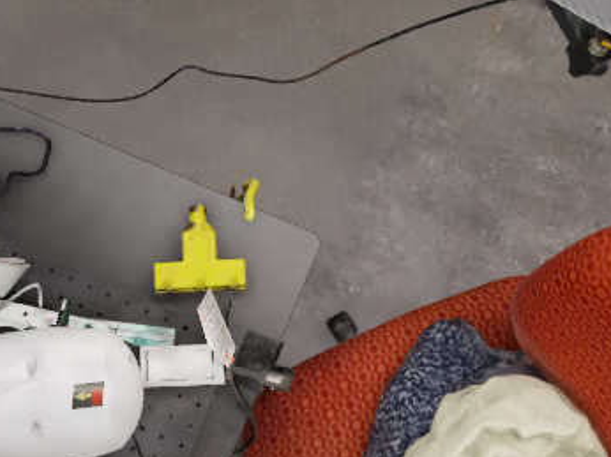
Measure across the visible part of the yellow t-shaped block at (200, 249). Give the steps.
Physical span ≈ 10.8 cm
Opposite edges: (200, 204), (200, 291)
Apparent span = 291 - 204 = 87 px
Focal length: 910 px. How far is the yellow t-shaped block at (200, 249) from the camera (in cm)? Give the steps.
Depth = focal length · physical span / apparent span = 910 · 10.8 / 87 = 113.0 cm
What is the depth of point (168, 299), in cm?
110.2
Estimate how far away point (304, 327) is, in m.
1.830
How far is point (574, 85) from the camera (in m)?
1.913
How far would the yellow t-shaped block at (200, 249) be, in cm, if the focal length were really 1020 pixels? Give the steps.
Depth = focal length · physical span / apparent span = 1020 · 10.8 / 87 = 126.6 cm
